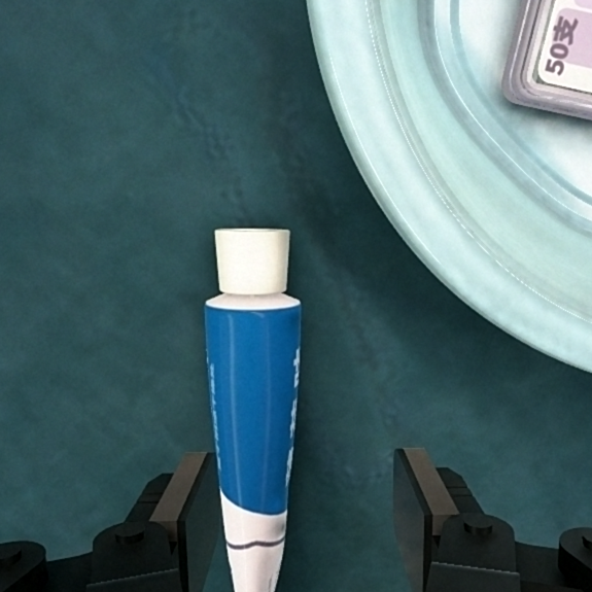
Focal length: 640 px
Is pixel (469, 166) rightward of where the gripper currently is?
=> yes
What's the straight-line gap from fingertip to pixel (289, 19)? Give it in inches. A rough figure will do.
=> approx. 7 inches
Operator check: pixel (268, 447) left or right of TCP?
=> left
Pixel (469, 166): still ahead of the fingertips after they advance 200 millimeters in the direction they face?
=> no
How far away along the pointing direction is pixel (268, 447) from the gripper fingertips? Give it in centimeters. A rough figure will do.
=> approx. 10 centimeters
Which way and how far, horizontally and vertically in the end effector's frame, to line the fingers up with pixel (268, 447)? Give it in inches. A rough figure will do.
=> left 1 inch, then down 1 inch
